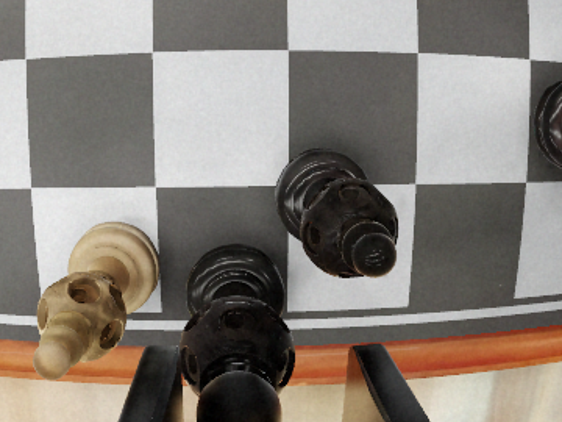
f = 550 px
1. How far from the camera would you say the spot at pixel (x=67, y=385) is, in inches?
about 8 inches
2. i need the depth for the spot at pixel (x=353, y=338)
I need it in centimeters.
about 17 centimeters
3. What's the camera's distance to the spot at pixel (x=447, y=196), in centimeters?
about 17 centimeters
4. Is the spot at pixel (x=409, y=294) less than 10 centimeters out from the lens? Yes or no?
no
